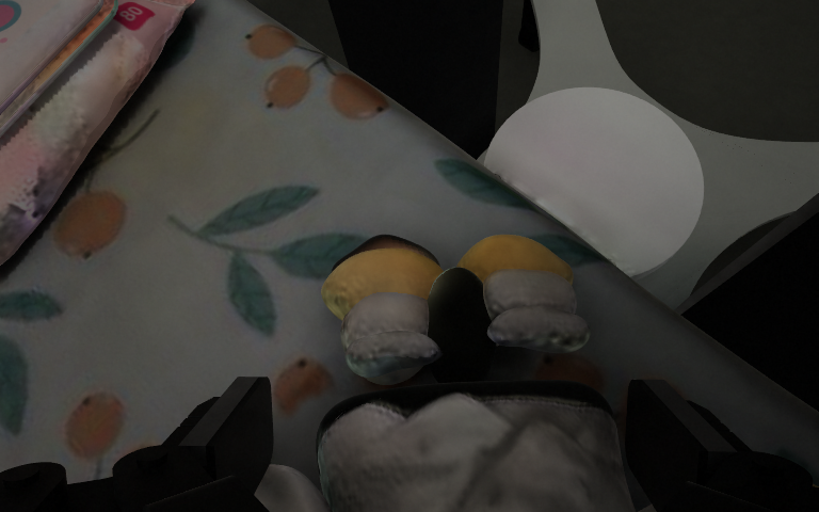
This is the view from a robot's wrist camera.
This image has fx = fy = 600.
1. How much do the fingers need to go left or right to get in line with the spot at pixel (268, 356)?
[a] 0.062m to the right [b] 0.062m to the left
b
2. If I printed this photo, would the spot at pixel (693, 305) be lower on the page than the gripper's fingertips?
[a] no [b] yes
a
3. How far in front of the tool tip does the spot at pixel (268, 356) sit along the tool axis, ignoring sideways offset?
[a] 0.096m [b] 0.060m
b
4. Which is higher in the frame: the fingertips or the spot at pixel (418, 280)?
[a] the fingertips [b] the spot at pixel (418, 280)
b
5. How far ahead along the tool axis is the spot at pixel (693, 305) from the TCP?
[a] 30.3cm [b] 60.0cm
a
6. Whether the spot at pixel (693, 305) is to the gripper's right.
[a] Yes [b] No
a
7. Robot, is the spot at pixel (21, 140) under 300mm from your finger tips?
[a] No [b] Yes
b
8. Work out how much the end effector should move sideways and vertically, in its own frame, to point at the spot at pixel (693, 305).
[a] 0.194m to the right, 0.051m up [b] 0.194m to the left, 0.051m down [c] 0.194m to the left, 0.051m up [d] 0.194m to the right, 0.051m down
d
